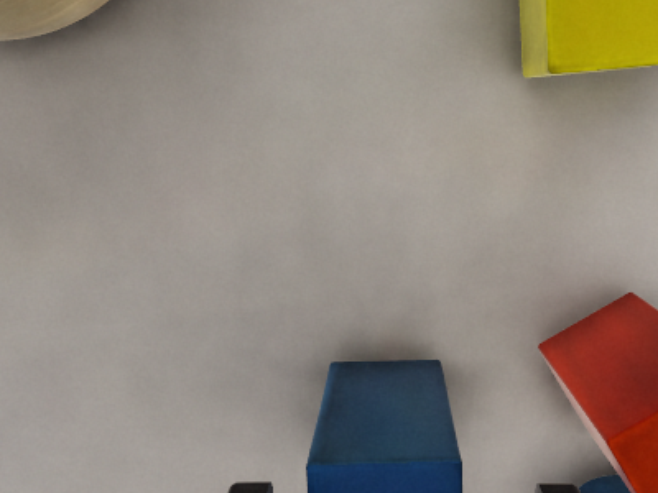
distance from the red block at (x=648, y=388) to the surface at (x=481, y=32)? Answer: 0.093 metres
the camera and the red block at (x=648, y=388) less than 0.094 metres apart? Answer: no
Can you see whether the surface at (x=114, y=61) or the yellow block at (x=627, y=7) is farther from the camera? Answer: the surface at (x=114, y=61)
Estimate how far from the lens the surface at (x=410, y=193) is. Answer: 0.186 metres
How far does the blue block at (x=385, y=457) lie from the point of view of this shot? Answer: 0.138 metres
